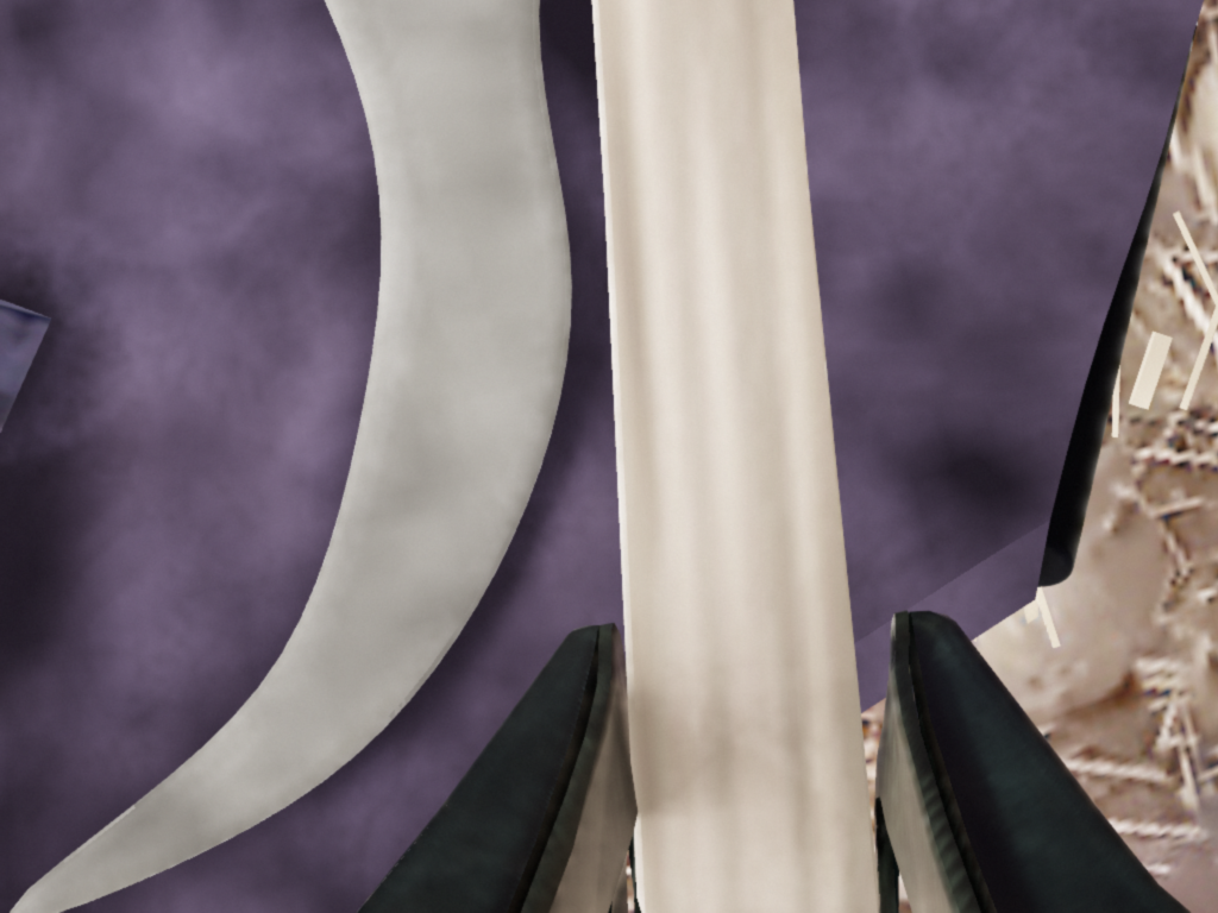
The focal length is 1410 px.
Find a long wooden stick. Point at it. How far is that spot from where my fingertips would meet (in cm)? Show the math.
Where the fingertips would meet: pixel (750, 698), depth ~ 9.9 cm
Long wooden stick: pixel (690, 125), depth ~ 8.0 cm
Ahead = object depth - fingertip depth = 8.0 - 9.9 = -1.9 cm
Right of the fingertips ~ -0.3 cm
Down from the fingertips ~ -3.8 cm
Distance = sqrt(ahead**2 + right**2 + down**2) = sqrt((-1.9)**2 + (-0.3)**2 + (-3.8)**2) = 4.3 cm
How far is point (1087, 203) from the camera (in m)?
0.207
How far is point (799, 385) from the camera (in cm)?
8.4
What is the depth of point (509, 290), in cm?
20.2
